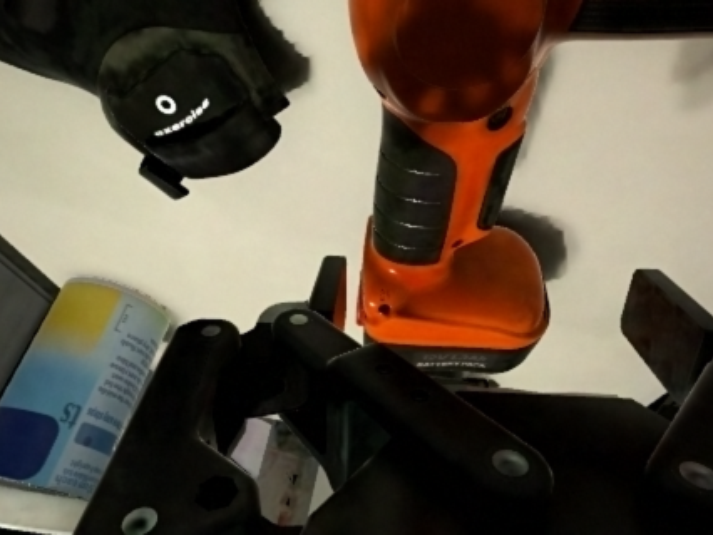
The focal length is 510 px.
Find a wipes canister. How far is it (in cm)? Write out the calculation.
Position in the image: (74, 410)
Opposite edges: (18, 367), (127, 421)
Apparent size = sqrt((127 - 18)^2 + (421 - 367)^2) = 122 px
Actual size: about 10.5 cm
Depth = focal length * actual size / apparent size = 510 * 10.5 / 122 = 43.9 cm
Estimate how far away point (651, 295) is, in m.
0.14
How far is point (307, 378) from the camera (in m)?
0.11
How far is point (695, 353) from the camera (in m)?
0.12
